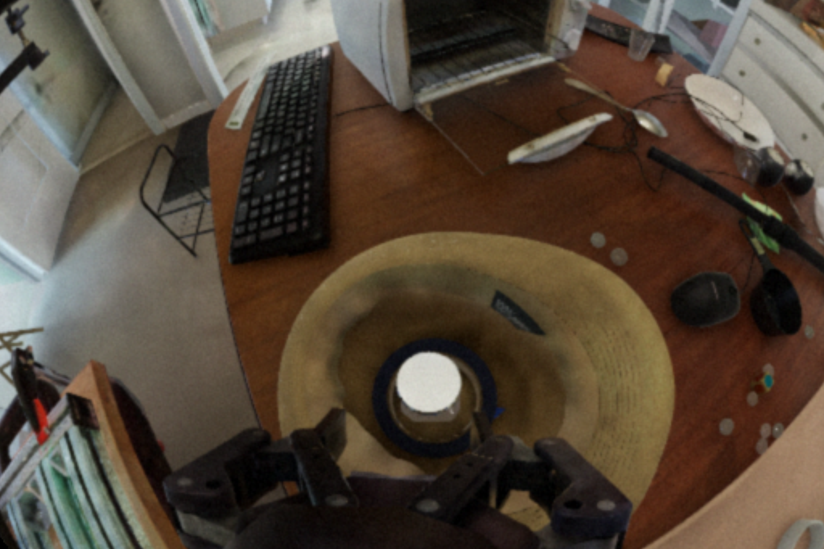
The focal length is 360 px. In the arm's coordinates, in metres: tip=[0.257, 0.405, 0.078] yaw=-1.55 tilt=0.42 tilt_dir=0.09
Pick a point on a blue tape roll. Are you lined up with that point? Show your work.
Blue tape roll: at (488, 398)
Going straight down, the gripper lands at: (425, 427)
Gap right in the picture ≈ 0.056 m
Gap up in the picture ≈ 0.024 m
Picture right, in the arm's axes = (cos(yaw), sin(yaw)) = (cos(-1.55), sin(-1.55)) = (0.021, -1.000)
Picture up, in the arm's axes = (-sin(yaw), cos(yaw)) = (1.000, 0.021)
Move = gap right × picture right + gap up × picture up = 0.056 × (0.021, -1.000) + 0.024 × (1.000, 0.021) = (0.025, -0.055) m
New position = tip + move = (0.257, 0.405) + (0.025, -0.055) = (0.282, 0.350) m
Distance to move = √(0.025² + (-0.055)²) = 0.060 m
Lined up (within 0.02 m)? 0.060 ≥ 0.02, so no
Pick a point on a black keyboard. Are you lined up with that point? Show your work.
Black keyboard: at (284, 156)
Going straight down, the gripper lands at: (425, 427)
Gap right in the picture ≈ -0.197 m
Gap up in the picture ≈ 0.325 m
Picture right, in the arm's axes = (cos(yaw), sin(yaw)) = (cos(-1.55), sin(-1.55)) = (0.021, -1.000)
Picture up, in the arm's axes = (-sin(yaw), cos(yaw)) = (1.000, 0.021)
Move = gap right × picture right + gap up × picture up = -0.197 × (0.021, -1.000) + 0.325 × (1.000, 0.021) = (0.321, 0.204) m
New position = tip + move = (0.257, 0.405) + (0.321, 0.204) = (0.578, 0.609) m
Distance to move = √(0.321² + 0.204²) = 0.380 m
Lined up (within 0.02 m)? 0.380 ≥ 0.02, so no
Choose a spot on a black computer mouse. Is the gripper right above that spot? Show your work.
Black computer mouse: at (699, 309)
Going straight down, the gripper lands at: (425, 427)
Gap right in the picture ≈ 0.302 m
Gap up in the picture ≈ 0.093 m
Picture right, in the arm's axes = (cos(yaw), sin(yaw)) = (cos(-1.55), sin(-1.55)) = (0.021, -1.000)
Picture up, in the arm's axes = (-sin(yaw), cos(yaw)) = (1.000, 0.021)
Move = gap right × picture right + gap up × picture up = 0.302 × (0.021, -1.000) + 0.093 × (1.000, 0.021) = (0.099, -0.300) m
New position = tip + move = (0.257, 0.405) + (0.099, -0.300) = (0.356, 0.105) m
Distance to move = √(0.099² + (-0.300)²) = 0.316 m
Lined up (within 0.02 m)? 0.316 ≥ 0.02, so no
